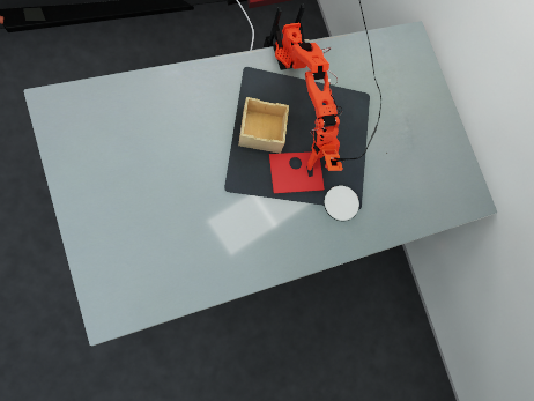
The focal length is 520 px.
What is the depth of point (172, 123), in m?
1.475
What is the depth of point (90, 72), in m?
2.204
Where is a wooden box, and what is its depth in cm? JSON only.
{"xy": [259, 119], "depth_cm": 153.7}
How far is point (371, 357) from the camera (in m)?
2.226
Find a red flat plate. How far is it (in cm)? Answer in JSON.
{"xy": [288, 177], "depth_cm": 152.0}
